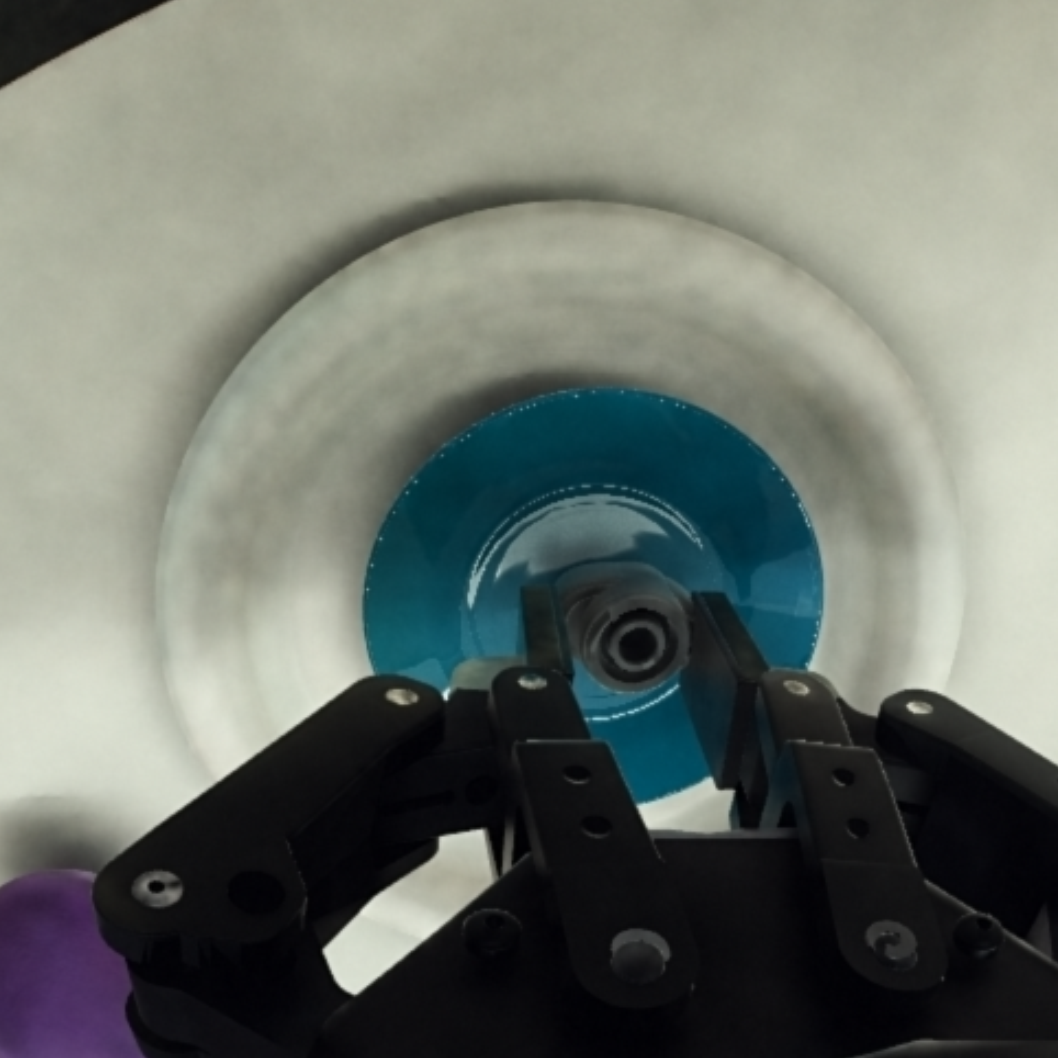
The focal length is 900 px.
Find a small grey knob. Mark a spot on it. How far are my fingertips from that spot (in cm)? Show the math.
Where the fingertips would meet: pixel (624, 625), depth ≈ 17.2 cm
Small grey knob: pixel (600, 602), depth ≈ 16.0 cm
Ahead = object depth - fingertip depth = 16.0 - 17.2 = -1.2 cm
Right of the fingertips ≈ -0.7 cm
Down from the fingertips ≈ -0.5 cm
Total distance = sqrt(ahead^2 + right^2 + down^2) = sqrt((-1.2)^2 + (-0.7)^2 + (-0.5)^2) = 1.5 cm
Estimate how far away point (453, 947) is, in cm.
8.2
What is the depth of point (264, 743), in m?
0.200
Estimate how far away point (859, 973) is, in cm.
7.0
